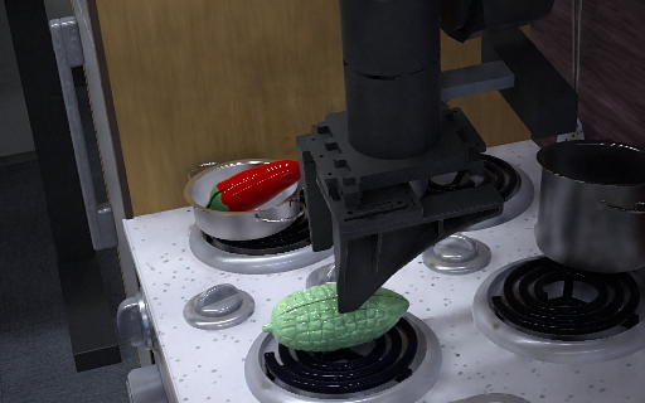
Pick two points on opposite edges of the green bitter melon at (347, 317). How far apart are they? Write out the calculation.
Physical size ≈ 8.5 cm
Endpoints: (271, 317), (400, 317)
Size in pixels = 400 − 271 = 129 px
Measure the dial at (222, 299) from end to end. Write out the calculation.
Physical size ≈ 3.5 cm
Endpoints: (194, 309), (240, 294)
Size in pixels = √((240 − 194)² + (309 − 294)²) = 48 px
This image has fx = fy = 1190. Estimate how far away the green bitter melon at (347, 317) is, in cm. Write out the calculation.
Distance from the camera = focal length × physical size / size in pixels = 1190 × 8.5 / 129 = 78.4 cm
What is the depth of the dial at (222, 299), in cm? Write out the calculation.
Distance from the camera = focal length × physical size / size in pixels = 1190 × 3.5 / 48 = 86.8 cm
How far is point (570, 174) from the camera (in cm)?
88.1
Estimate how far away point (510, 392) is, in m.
0.75
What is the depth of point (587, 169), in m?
0.88
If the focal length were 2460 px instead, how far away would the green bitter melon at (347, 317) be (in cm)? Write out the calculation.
Distance from the camera = focal length × physical size / size in pixels = 2460 × 8.5 / 129 = 162.1 cm
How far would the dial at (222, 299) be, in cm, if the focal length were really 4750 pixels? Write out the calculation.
Distance from the camera = focal length × physical size / size in pixels = 4750 × 3.5 / 48 = 346.4 cm
